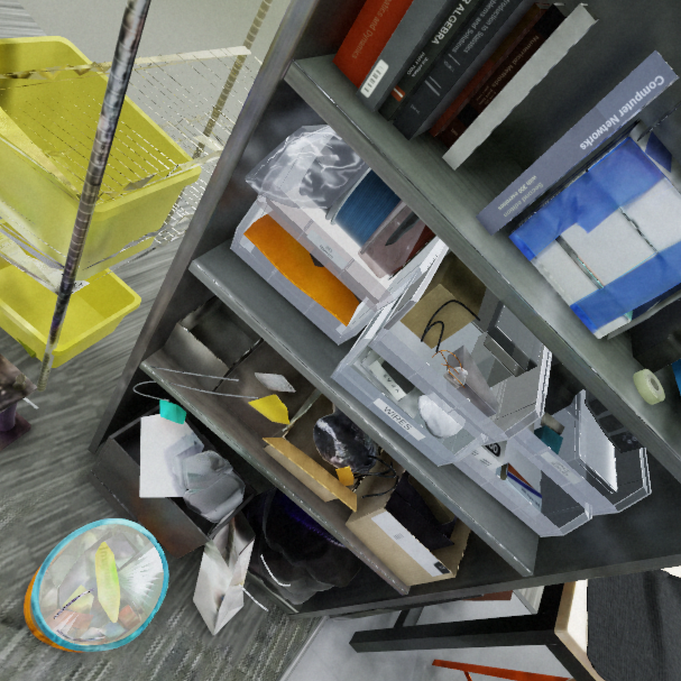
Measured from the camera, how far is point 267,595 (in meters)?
1.59

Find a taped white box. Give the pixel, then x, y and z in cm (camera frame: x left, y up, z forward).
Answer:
(620,251), at (-35.5, 11.2, 53.8)

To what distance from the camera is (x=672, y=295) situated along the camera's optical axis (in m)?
0.56

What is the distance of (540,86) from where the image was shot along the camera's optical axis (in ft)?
2.33

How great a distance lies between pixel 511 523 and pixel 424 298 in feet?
1.64

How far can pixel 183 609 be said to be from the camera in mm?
1473

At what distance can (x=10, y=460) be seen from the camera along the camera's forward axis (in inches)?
56.81

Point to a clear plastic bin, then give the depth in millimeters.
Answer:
(637, 472), 790 millimeters

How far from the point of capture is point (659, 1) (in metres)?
0.59

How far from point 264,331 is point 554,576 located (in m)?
0.70

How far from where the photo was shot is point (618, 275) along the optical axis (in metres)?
0.55

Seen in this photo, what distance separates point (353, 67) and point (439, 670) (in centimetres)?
211.6

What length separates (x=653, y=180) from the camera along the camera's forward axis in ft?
1.60

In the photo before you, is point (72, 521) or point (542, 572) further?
point (72, 521)

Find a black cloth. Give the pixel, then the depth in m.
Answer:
(659, 660), 1.076 m

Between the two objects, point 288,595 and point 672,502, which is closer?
point 672,502

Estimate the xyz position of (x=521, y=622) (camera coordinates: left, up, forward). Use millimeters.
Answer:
(-467, -723, 1124)

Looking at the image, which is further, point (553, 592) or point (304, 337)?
point (553, 592)

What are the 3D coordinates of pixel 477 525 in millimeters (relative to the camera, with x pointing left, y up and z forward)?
(-262, -352, 838)

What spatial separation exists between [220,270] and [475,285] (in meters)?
0.45
